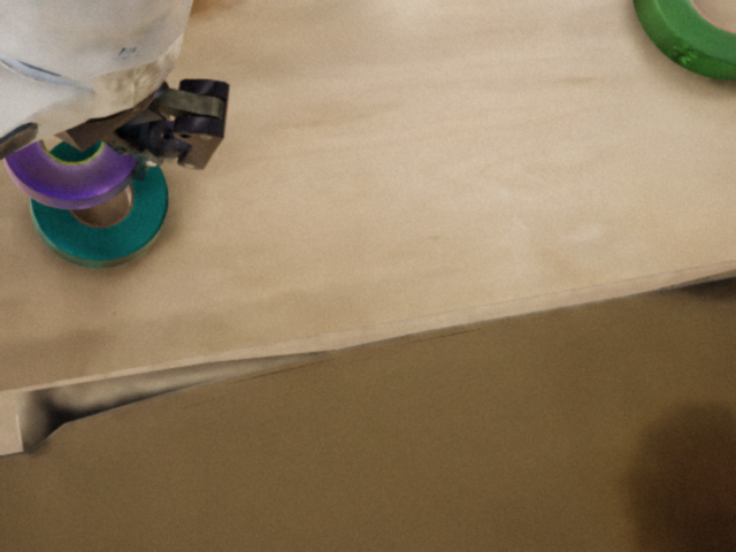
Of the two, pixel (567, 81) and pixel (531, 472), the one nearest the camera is pixel (531, 472).
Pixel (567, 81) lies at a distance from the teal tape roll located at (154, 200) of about 265 mm.
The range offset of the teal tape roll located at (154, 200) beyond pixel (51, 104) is 250 mm.
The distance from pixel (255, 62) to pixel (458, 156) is 131 mm.
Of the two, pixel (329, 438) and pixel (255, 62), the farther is pixel (255, 62).
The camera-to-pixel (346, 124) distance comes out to 805 mm.
